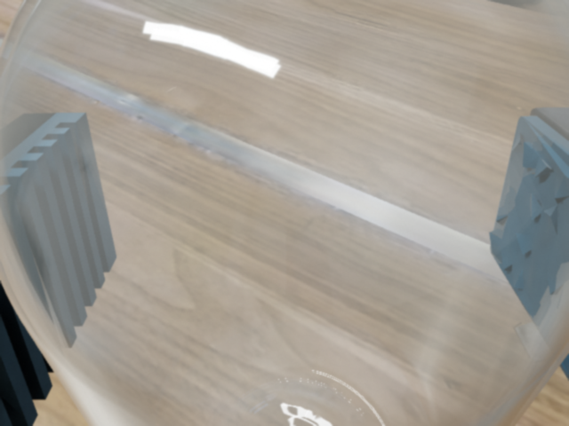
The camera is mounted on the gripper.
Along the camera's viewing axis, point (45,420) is twenty-two centimetres out.
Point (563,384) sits twenty-one centimetres from the camera.
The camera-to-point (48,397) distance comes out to twenty-two centimetres.
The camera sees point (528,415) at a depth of twenty-one centimetres.
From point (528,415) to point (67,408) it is nineteen centimetres.
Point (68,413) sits twenty-two centimetres from the camera.
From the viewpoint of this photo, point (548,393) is twenty-one centimetres away.
